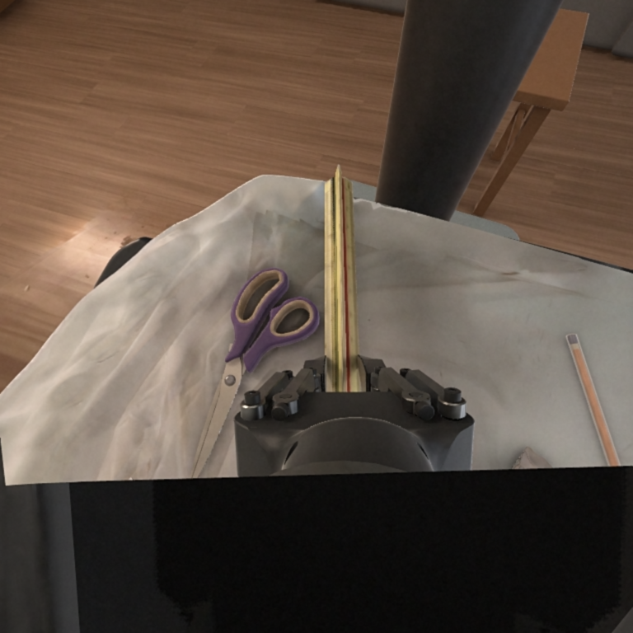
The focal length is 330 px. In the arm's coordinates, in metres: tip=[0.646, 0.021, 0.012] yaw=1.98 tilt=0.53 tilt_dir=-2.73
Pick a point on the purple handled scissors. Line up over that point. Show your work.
Purple handled scissors: pixel (227, 382)
Going straight down, the gripper lands at: (341, 370)
Offset right in the picture ≈ -0.095 m
Offset up in the picture ≈ -0.010 m
Picture right, in the arm's axes = (cos(yaw), sin(yaw)) = (cos(1.98), sin(1.98)) = (-0.398, 0.917)
Picture up, in the arm's axes = (-sin(yaw), cos(yaw)) = (-0.917, -0.398)
Move = offset right * picture right + offset up * picture up = -0.095 * (-0.398, 0.917) + (-0.010) * (-0.917, -0.398) = (0.047, -0.083) m
Target = tip + move = (0.646, 0.021) + (0.047, -0.083) = (0.693, -0.062) m
Distance to move = sqrt(0.047^2 + (-0.083)^2) = 0.095 m
Lined up before moving (within 0.02 m)? 0.095 >= 0.02, so no
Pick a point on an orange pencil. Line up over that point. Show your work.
Orange pencil: pixel (593, 406)
Going straight down, the gripper lands at: (341, 370)
Offset right in the picture ≈ 0.194 m
Offset up in the picture ≈ -0.033 m
Picture right, in the arm's axes = (cos(yaw), sin(yaw)) = (cos(1.98), sin(1.98)) = (-0.398, 0.917)
Picture up, in the arm's axes = (-sin(yaw), cos(yaw)) = (-0.917, -0.398)
Move = offset right * picture right + offset up * picture up = 0.194 * (-0.398, 0.917) + (-0.033) * (-0.917, -0.398) = (-0.047, 0.191) m
Target = tip + move = (0.646, 0.021) + (-0.047, 0.191) = (0.599, 0.212) m
Distance to move = sqrt((-0.047)^2 + 0.191^2) = 0.197 m
Lined up before moving (within 0.02 m)? 0.197 >= 0.02, so no
